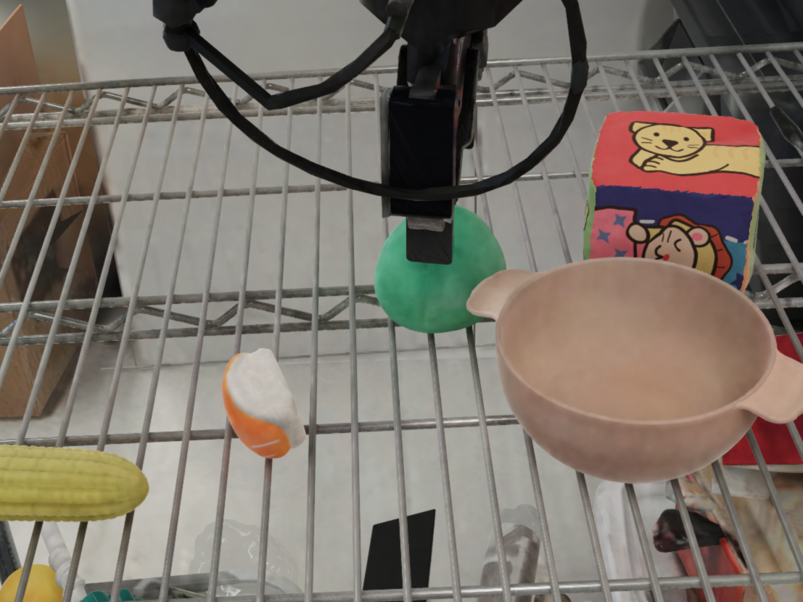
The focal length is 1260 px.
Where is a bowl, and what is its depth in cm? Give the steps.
Position in the image: (613, 407)
Opposite edges: (510, 408), (755, 303)
Size in the image = sqrt((755 - 510)^2 + (408 - 303)^2) = 267 px
Real size: about 12.4 cm
Depth = focal length * real size / size in the image = 1260 * 12.4 / 267 = 58.5 cm
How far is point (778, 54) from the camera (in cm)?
118.8
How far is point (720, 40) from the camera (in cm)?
120.9
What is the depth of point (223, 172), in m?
0.80
